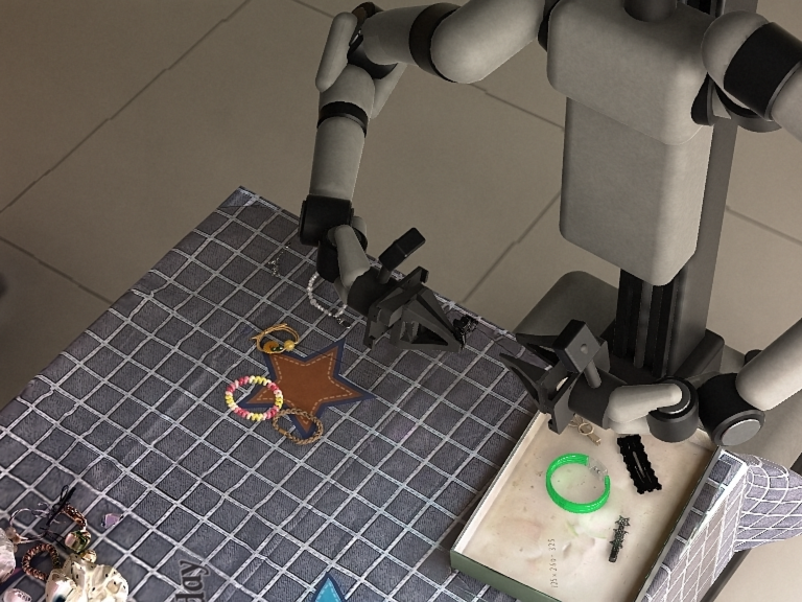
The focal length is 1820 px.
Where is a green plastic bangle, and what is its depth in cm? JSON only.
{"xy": [588, 508], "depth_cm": 211.6}
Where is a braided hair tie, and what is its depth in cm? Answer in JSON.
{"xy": [287, 411], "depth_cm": 223.3}
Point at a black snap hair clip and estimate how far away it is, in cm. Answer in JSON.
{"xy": [654, 484], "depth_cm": 213.9}
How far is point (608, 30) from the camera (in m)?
2.046
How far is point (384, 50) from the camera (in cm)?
229.2
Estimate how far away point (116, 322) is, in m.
2.336
